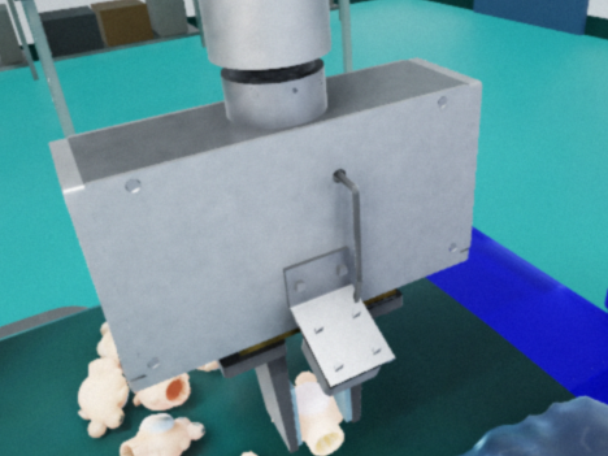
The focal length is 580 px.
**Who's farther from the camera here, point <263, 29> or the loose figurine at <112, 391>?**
I think the loose figurine at <112, 391>.

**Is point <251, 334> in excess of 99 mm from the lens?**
yes

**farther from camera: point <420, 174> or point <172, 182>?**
It would be point <420, 174>.

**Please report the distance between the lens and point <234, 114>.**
Depth: 197 mm.

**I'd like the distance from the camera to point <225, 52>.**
Looks like 181 mm.

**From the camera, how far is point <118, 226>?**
Approximately 179 mm.

